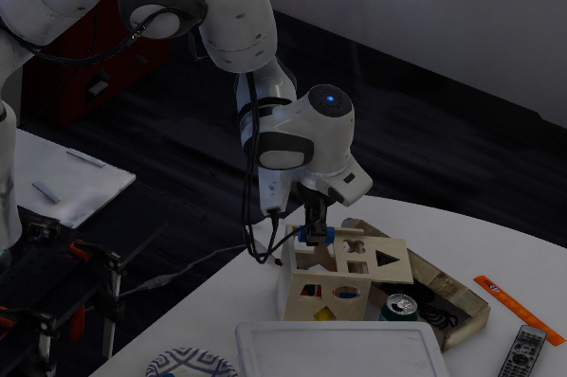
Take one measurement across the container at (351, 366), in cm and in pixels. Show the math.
Real size: about 33.9 cm
Edge pixels: (238, 366), (446, 366)
Size in pixels = 446 - 238 = 208 px
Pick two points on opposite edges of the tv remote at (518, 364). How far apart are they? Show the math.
Real size: about 5.0 cm
Edge pixels: (505, 359), (531, 370)
Size in pixels = sqrt((531 - 505)^2 + (370 - 359)^2) = 28 px
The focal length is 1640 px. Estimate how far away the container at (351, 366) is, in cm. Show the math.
Distance = focal length * real size / size in pixels = 1640 * 33.9 / 208 = 267.3 cm
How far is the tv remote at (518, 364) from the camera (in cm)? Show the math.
Distance = focal length * real size / size in pixels = 1640 * 5.0 / 28 = 292.9 cm
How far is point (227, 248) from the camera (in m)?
4.261
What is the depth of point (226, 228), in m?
4.345
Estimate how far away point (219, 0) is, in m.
2.290
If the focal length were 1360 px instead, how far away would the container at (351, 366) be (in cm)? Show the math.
Distance = focal length * real size / size in pixels = 1360 * 33.9 / 208 = 221.7 cm
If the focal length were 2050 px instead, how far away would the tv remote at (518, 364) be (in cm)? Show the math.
Distance = focal length * real size / size in pixels = 2050 * 5.0 / 28 = 366.1 cm
